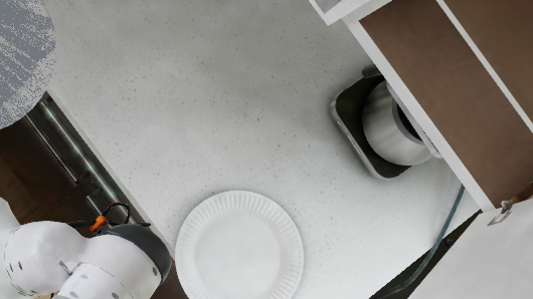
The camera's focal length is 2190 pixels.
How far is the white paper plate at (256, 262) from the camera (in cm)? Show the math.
Real span ≈ 22.6 cm
Edges: (174, 256), (303, 256)
Apparent span = 303 − 174 = 129 px
Distance = focal length × real span ÷ apparent span = 2190 × 22.6 ÷ 129 = 383.7 cm
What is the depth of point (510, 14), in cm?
299.7
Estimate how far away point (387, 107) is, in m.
3.650
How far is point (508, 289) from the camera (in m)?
2.845
